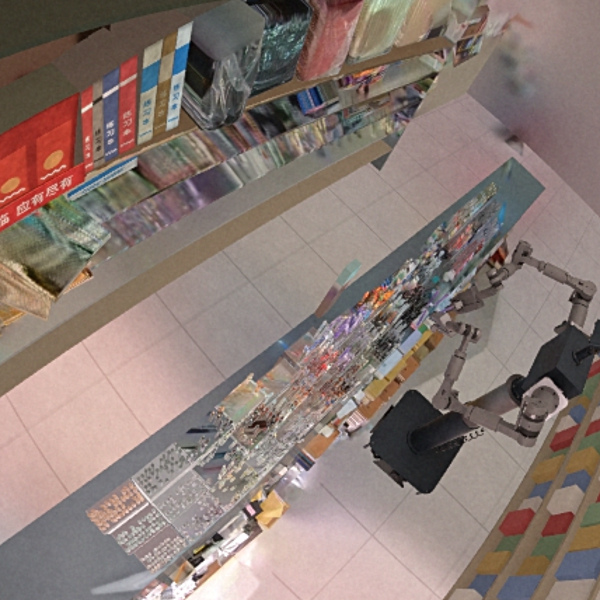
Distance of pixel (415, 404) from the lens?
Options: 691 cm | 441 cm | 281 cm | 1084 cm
281 cm
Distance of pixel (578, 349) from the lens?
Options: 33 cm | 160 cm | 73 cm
160 cm
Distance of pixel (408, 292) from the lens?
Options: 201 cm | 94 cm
201 cm
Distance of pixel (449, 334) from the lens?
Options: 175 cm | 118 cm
175 cm
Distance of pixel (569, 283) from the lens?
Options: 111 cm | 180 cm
180 cm
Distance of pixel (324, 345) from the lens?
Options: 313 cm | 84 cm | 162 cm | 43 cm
162 cm
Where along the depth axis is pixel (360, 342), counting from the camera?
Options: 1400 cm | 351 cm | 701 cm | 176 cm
176 cm
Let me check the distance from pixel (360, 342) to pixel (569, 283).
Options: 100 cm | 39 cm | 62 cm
100 cm
